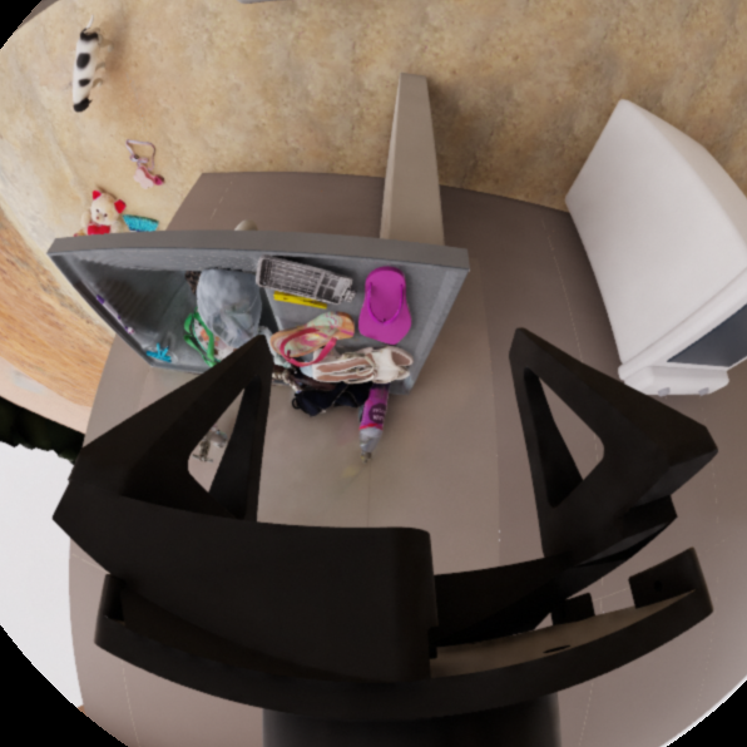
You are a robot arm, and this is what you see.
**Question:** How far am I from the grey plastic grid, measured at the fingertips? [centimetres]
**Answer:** about 43.9 cm

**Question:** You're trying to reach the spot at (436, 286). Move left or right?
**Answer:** right

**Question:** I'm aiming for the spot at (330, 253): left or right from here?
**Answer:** left

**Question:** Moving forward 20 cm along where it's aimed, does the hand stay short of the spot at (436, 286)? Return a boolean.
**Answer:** true

